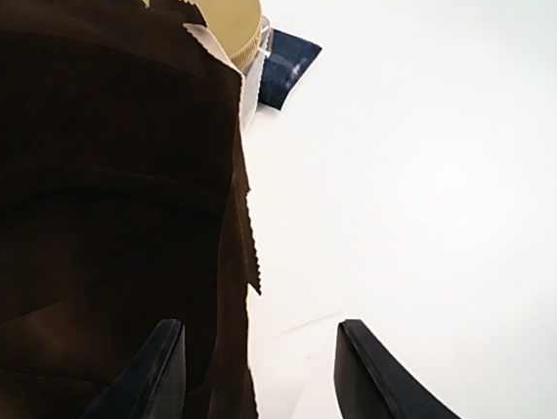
Q: How far from the camera would you say the surface at (94, 237) is in cm?
A: 37.5
Q: Estimate depth: the surface at (140, 192). In cm, please.
A: 38.2
Q: Tell me how far into the scene the surface at (20, 395) sits, measured from the camera. In cm, please.
A: 24.5
Q: Which lies at the greater depth: the surface at (15, 95) or the surface at (222, 108)?
A: surface at (15, 95)
Q: From the viewpoint of this shot, is the surface at (225, 94) under 8 cm away? (yes/no)
A: no
Q: What's the straight distance from the surface at (140, 192) over to the surface at (225, 94) in cm?
A: 22.0
Q: Quick one: depth of the surface at (83, 30) in cm?
A: 17.5
